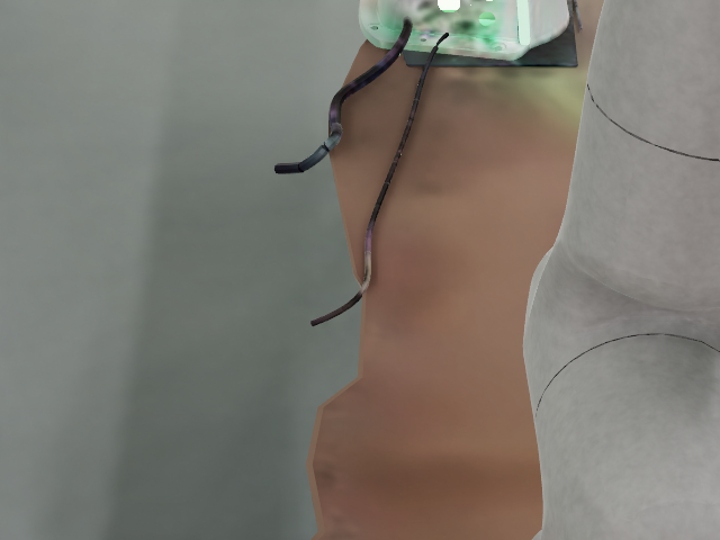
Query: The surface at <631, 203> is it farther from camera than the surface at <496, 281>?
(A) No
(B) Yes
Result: (A) No
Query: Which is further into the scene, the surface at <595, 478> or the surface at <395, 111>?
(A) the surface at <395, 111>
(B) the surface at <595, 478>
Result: (A) the surface at <395, 111>
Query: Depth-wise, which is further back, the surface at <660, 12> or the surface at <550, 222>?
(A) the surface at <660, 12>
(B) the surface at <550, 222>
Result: (B) the surface at <550, 222>
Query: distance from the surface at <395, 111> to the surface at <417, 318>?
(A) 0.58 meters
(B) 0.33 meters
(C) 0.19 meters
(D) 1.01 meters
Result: (B) 0.33 meters
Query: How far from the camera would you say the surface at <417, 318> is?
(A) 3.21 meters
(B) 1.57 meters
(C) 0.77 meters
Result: (B) 1.57 meters
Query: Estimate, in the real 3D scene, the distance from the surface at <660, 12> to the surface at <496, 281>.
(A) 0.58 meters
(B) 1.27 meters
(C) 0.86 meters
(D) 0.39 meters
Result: (C) 0.86 meters
